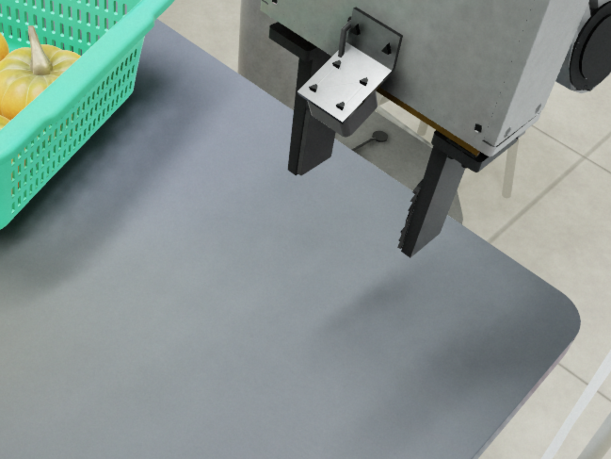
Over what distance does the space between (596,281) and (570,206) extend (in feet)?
0.740

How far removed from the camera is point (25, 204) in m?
0.590

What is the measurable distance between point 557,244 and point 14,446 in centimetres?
143.0

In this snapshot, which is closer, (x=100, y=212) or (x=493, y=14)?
(x=493, y=14)

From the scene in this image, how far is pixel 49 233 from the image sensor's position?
1.881 feet

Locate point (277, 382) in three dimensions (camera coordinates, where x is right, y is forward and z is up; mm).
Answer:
(-18, 503, -97)

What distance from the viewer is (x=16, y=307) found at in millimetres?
526

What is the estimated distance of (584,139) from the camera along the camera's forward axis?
1969 millimetres

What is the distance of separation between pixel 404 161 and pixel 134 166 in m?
0.795

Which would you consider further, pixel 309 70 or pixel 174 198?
pixel 174 198

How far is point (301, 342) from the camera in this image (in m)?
0.527

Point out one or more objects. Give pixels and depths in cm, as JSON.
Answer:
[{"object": "green plastic basket", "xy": [99, 83], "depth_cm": 60.1}]

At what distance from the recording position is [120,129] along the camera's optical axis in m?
0.659

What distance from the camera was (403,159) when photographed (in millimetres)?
1365

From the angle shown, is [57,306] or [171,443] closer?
[171,443]

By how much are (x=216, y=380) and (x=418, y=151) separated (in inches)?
37.40

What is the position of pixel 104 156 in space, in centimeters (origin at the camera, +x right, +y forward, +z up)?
(-15.5, 63.4, 5.6)

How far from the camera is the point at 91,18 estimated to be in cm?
67.0
